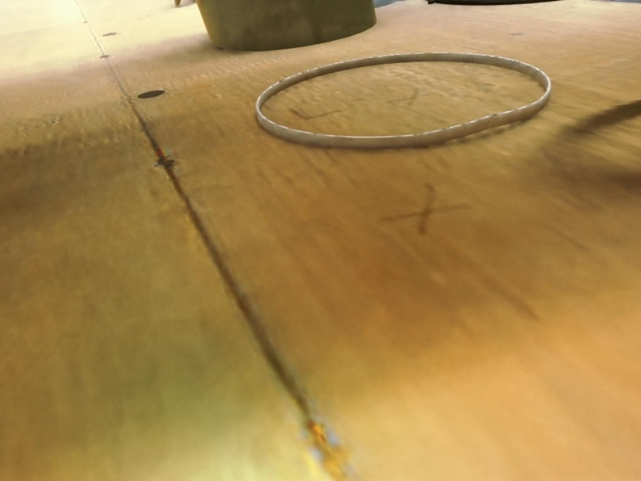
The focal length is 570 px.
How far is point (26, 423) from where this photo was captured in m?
0.065

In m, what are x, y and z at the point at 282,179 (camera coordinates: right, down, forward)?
(-0.008, -0.013, 0.119)

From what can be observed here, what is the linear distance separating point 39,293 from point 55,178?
5.2 centimetres

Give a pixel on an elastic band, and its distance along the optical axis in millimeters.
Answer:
(460,131), 126 millimeters

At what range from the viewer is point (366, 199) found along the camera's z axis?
10.7cm

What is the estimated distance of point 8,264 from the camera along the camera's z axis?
0.324 ft

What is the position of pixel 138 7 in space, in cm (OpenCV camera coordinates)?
(-13.7, -17.5, 42.5)

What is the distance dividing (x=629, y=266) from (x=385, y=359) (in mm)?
38

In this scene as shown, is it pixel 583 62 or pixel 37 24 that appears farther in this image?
pixel 37 24

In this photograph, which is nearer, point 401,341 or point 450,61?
point 401,341

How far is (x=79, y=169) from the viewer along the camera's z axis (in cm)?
13.7

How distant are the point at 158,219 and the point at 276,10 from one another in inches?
5.89

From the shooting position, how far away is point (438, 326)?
0.241 feet

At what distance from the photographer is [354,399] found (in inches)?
2.52

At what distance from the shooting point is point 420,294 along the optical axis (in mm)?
80

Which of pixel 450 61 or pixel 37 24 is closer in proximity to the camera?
pixel 450 61

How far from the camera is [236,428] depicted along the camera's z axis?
0.203 feet

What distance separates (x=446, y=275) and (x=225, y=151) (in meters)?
0.072
